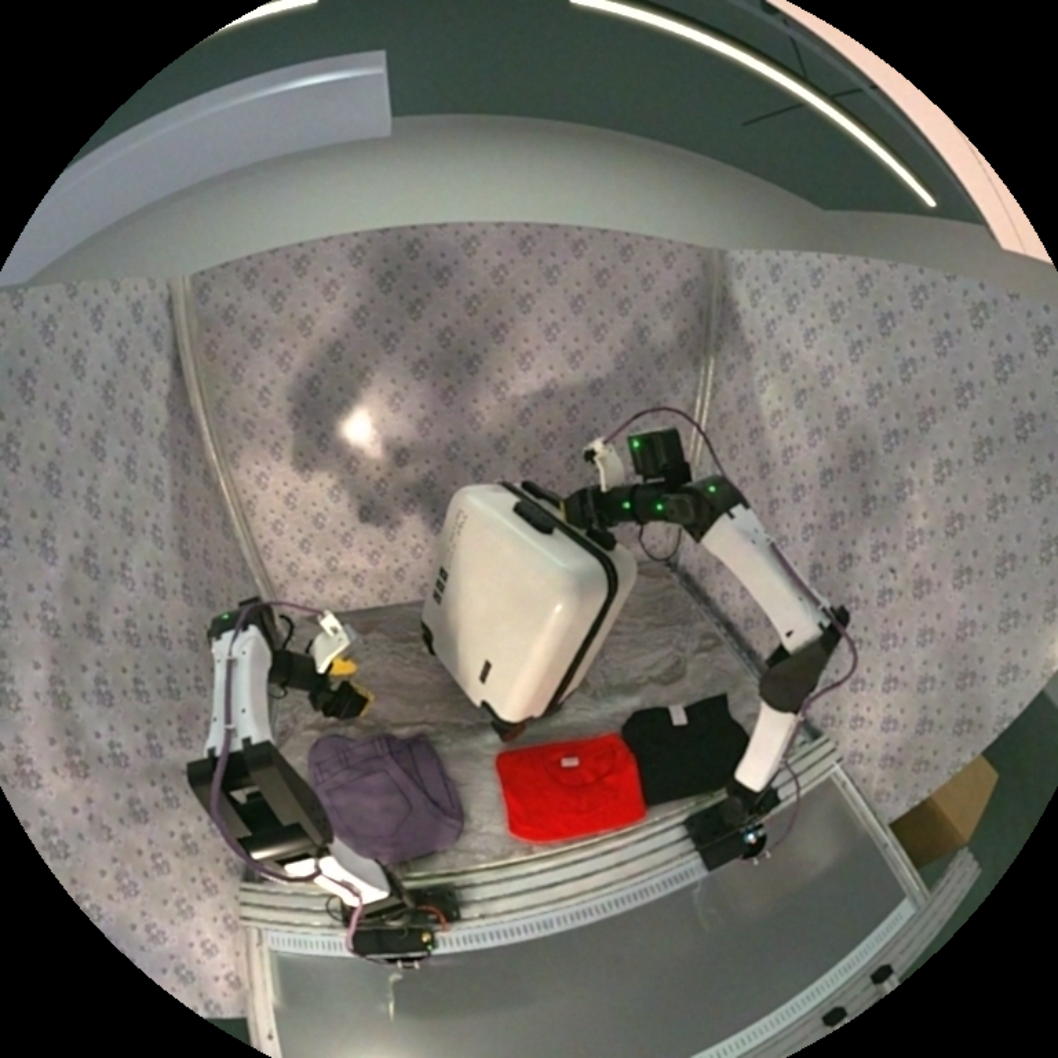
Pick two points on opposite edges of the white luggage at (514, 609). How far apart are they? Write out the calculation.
True span ~ 32.8 cm
Edge pixels: (434, 565), (595, 654)
Span in the image = sqrt((595 - 434)**2 + (654 - 565)**2) = 184 px
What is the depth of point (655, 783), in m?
0.62
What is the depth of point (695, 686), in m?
0.83
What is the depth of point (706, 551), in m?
1.11
